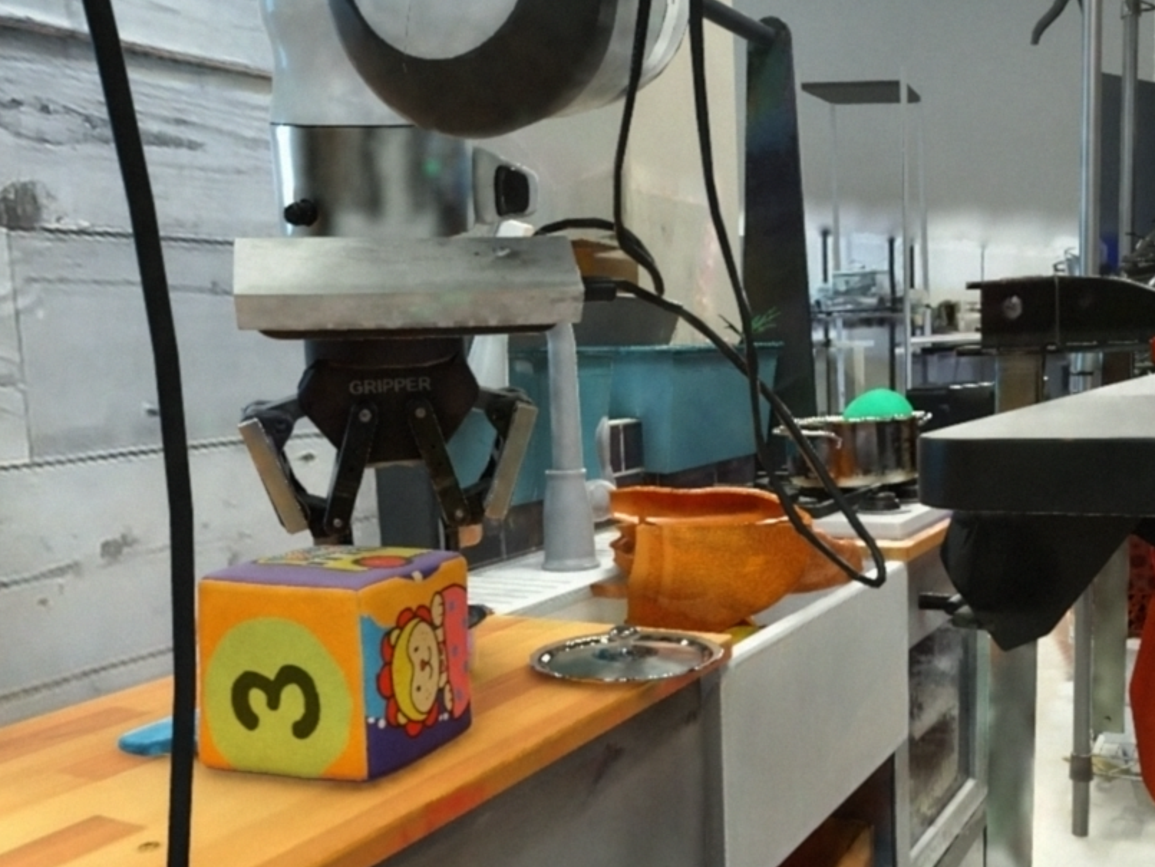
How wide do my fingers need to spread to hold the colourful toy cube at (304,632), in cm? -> Measured across, the colourful toy cube at (304,632) comes to 10.8 cm.
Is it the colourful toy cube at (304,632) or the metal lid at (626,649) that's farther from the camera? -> In this photo, of the colourful toy cube at (304,632) and the metal lid at (626,649), the more distant one is the metal lid.
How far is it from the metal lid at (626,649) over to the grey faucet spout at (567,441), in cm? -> The vector from the metal lid at (626,649) to the grey faucet spout at (567,441) has a length of 30.7 cm.
